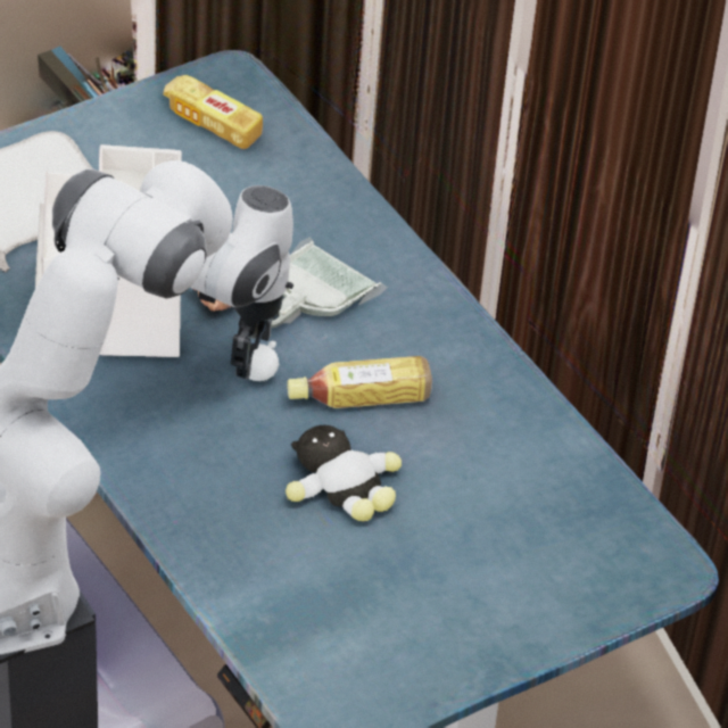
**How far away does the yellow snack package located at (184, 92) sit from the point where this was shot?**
around 488 centimetres

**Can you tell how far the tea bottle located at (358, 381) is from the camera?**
around 444 centimetres

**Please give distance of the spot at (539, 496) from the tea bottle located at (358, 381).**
around 33 centimetres

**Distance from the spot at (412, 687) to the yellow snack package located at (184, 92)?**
around 124 centimetres

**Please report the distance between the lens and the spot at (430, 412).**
around 448 centimetres

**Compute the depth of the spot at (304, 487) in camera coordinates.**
around 433 centimetres

